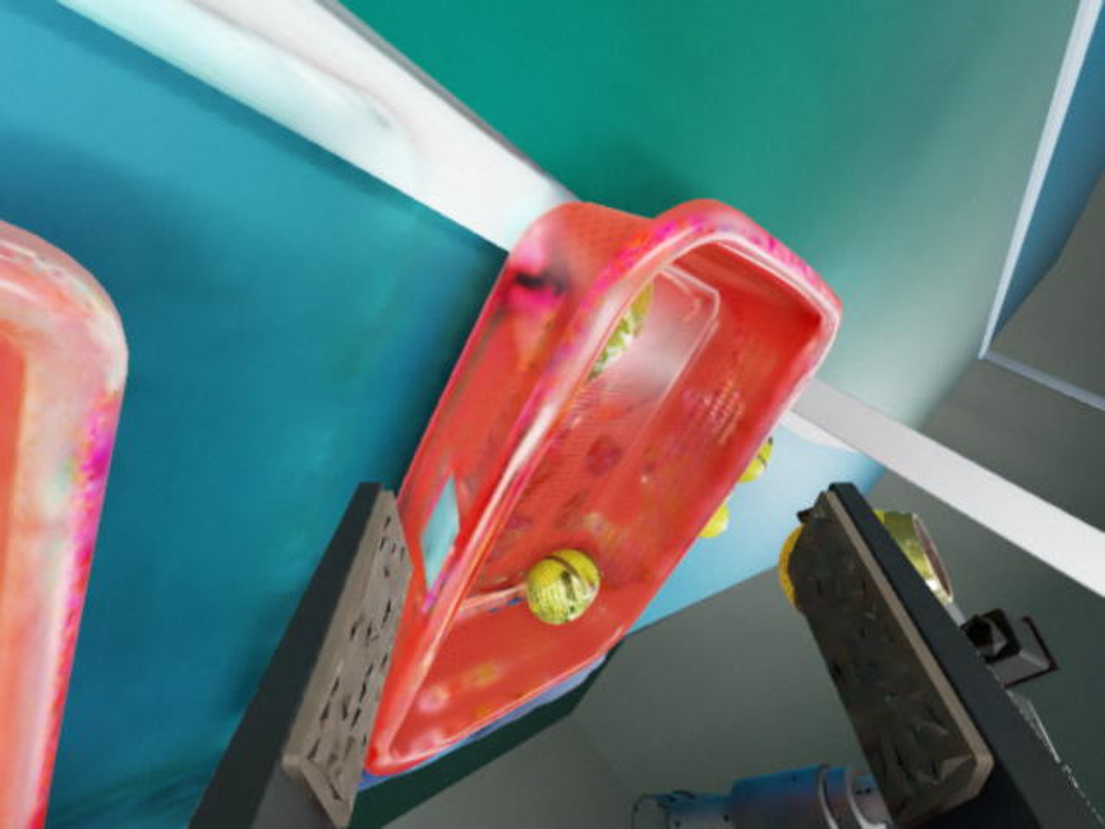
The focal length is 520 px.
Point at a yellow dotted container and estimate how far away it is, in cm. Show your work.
Pixel: (563, 589)
Endpoints: (533, 614), (593, 554)
Apparent size = sqrt((593 - 533)**2 + (614 - 554)**2) = 85 px
Actual size ~ 7.0 cm
Distance from the camera = focal length * actual size / apparent size = 520 * 7.0 / 85 = 42.8 cm
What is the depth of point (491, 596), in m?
0.423
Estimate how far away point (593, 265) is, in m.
0.190
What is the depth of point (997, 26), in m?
0.459
